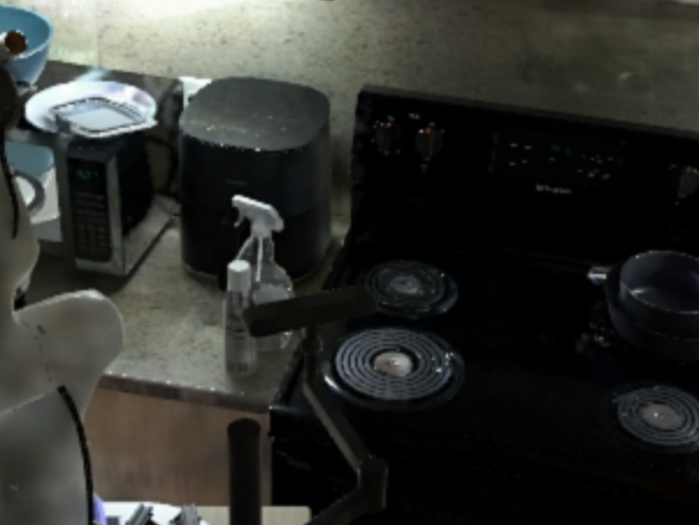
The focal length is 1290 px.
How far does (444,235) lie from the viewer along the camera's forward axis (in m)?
2.470

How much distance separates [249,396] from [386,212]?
0.500 meters

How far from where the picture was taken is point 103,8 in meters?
2.527

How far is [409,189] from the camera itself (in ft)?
7.938

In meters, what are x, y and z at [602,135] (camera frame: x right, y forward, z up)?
(0.459, 2.296, 0.230)

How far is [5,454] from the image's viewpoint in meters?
1.687

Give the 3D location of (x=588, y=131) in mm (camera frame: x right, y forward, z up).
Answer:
(434, 2299, 238)

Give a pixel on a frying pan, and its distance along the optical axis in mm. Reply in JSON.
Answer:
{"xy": [644, 342], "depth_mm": 2158}

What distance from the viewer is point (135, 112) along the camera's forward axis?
2.332 metres

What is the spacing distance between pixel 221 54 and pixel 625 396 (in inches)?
40.54

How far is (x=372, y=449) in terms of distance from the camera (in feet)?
6.655

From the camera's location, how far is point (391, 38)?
2417 mm

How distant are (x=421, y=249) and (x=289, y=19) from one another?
0.501 metres

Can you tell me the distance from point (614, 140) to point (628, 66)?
0.150m

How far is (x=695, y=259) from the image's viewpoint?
228.9 centimetres
